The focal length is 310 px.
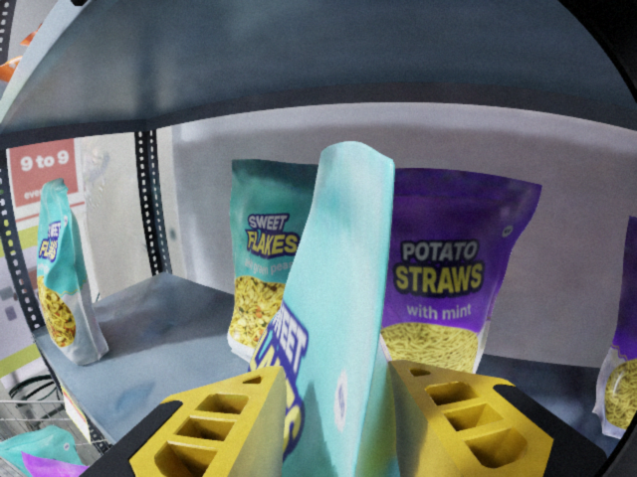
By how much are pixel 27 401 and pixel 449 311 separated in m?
0.713

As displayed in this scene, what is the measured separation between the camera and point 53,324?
33.1cm

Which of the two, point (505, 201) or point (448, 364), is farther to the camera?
point (448, 364)

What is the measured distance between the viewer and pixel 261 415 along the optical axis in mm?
62

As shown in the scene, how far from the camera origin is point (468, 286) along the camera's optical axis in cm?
27.1

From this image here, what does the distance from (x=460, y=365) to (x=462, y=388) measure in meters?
0.275

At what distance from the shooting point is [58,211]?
0.333 metres

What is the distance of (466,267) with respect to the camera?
274mm

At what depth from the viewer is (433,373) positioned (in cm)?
7.4

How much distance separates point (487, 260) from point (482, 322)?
0.067m

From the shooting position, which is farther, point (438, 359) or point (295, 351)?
point (438, 359)

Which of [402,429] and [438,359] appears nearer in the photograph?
[402,429]

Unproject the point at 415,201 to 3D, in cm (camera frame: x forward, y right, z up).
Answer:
(27.7, 9.0, 3.5)

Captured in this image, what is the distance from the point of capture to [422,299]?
275mm

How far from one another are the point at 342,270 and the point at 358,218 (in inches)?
0.93

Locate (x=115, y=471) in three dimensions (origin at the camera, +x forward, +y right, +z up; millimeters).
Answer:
(34, -35, -40)

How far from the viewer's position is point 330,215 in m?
0.102
